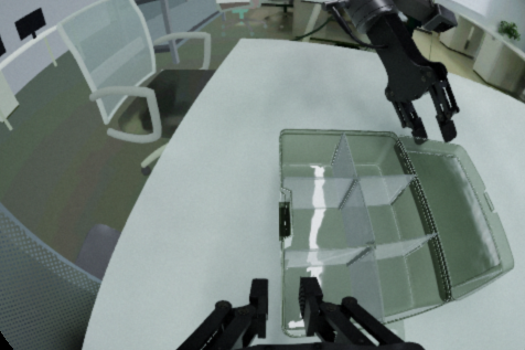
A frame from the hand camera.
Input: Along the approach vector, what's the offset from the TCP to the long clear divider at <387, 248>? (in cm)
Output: 2.2 centimetres
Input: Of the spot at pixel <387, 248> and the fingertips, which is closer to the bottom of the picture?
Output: the fingertips
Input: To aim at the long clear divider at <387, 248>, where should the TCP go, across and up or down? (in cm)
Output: 7.5 centimetres to the right / 0.6 centimetres up
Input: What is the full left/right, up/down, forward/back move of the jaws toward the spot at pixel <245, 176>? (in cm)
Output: 3.1 centimetres to the left / 4.6 centimetres up / 10.9 centimetres forward
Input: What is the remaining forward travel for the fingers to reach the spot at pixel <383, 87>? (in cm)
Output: 23.3 centimetres
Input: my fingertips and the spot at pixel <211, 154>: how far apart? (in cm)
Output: 16.1 centimetres
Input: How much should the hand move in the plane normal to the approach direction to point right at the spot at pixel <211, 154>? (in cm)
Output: 7.0 centimetres to the left / 6.6 centimetres up
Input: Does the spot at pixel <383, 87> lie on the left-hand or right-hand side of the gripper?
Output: right
